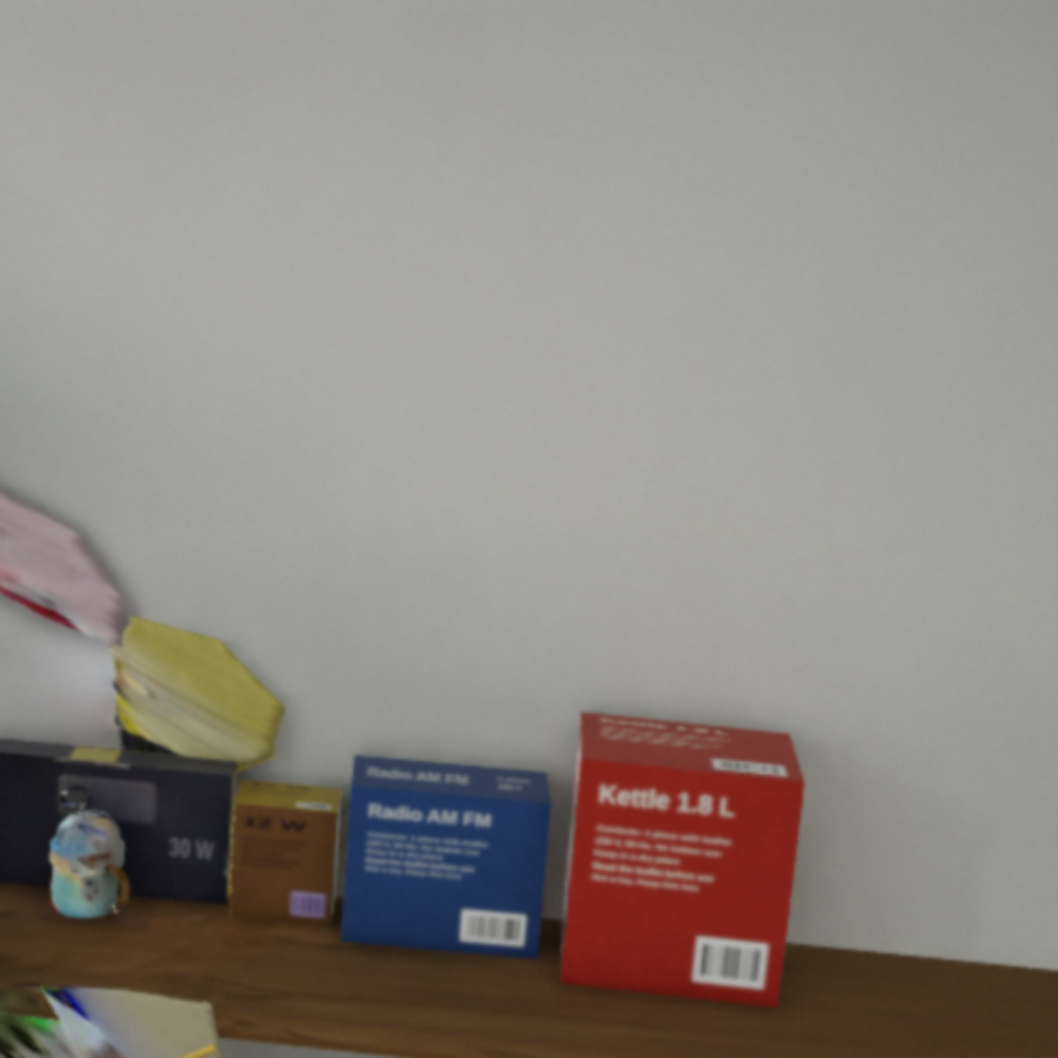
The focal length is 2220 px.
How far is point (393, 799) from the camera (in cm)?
196.4
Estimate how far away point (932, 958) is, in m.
2.07
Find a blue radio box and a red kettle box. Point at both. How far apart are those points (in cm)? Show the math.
Blue radio box: pixel (472, 882), depth: about 198.2 cm
Red kettle box: pixel (662, 843), depth: about 191.0 cm
Offset across the image: about 16.5 cm
Depth offset = 198.2 - 191.0 = 7.2 cm
Straight-line distance = sqrt(offset across the image^2 + depth offset^2) = sqrt(16.5^2 + 7.2^2) = 18.0 cm
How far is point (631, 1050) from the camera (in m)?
1.84
